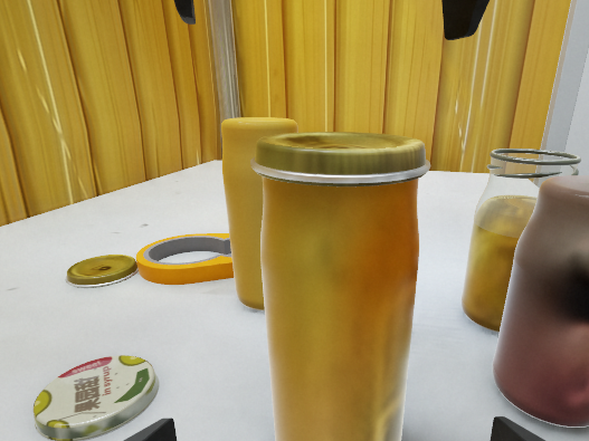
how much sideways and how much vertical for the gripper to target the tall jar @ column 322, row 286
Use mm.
left 4 millimetres / up 38 millimetres
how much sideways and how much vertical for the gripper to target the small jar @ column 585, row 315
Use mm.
right 110 millimetres / up 5 millimetres
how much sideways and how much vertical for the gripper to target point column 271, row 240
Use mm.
left 20 millimetres / up 50 millimetres
